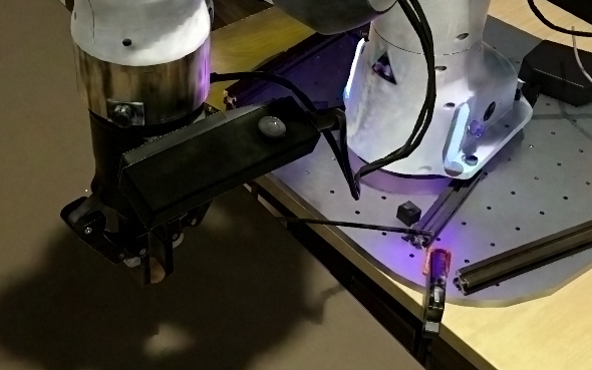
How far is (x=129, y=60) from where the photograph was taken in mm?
565

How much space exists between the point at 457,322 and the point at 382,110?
22.8 cm

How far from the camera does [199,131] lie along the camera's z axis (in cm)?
59.4

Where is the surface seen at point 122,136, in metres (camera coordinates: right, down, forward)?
(-0.113, -0.032, 0.612)

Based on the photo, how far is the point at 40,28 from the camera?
3.730 ft

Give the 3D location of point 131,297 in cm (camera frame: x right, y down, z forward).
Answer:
(-14.6, 10.0, 83.3)

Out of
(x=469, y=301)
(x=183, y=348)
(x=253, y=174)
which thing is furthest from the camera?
(x=469, y=301)

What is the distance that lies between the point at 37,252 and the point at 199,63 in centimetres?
35.3

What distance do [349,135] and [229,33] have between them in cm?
31.4

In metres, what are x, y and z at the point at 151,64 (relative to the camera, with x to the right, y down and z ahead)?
(-0.087, -0.072, 0.568)

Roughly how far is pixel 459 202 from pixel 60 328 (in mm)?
444

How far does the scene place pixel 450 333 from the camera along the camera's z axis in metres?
0.924

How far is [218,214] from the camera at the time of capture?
0.920 meters

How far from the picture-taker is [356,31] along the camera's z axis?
127.2 centimetres

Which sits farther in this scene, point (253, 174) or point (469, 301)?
point (469, 301)

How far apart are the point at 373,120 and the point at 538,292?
0.239 m

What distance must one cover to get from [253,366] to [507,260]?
31.0cm

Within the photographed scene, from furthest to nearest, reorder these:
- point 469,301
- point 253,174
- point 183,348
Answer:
point 469,301 → point 183,348 → point 253,174

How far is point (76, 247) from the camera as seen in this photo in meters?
0.873

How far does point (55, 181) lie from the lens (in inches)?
36.90

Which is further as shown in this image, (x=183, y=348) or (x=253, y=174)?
(x=183, y=348)

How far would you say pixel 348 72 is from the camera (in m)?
1.206
